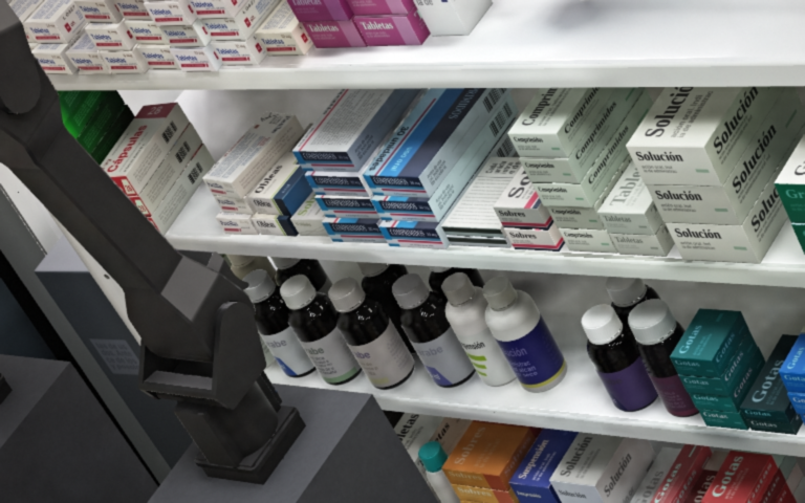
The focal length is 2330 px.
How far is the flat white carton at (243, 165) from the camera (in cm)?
222.5
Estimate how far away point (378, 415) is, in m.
1.765
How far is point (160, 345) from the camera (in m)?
1.706
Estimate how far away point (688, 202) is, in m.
1.833
